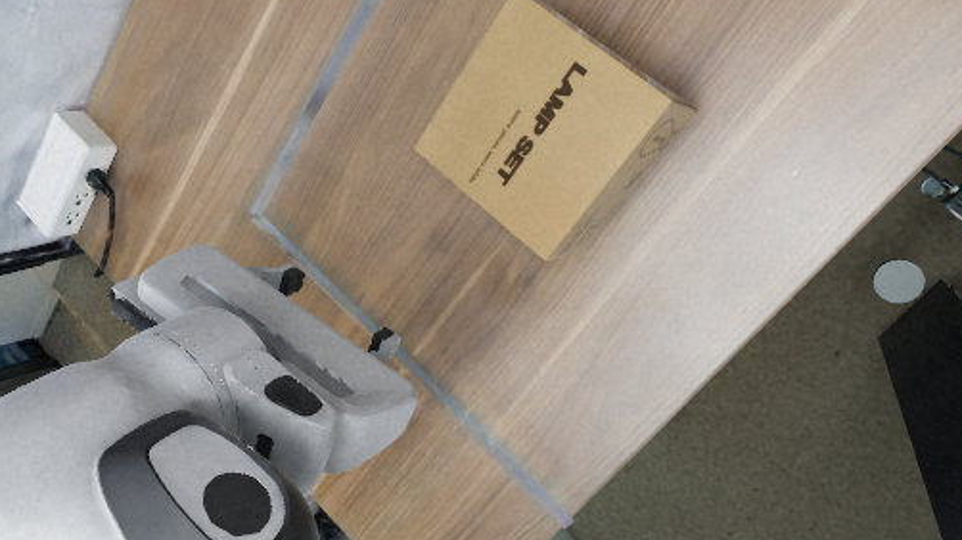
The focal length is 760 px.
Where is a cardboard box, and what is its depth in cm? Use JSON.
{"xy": [570, 125], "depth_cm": 58.1}
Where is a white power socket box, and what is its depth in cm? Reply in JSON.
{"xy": [45, 198], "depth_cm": 92.6}
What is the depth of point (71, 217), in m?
0.94
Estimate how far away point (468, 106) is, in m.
0.62
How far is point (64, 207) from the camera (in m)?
0.92
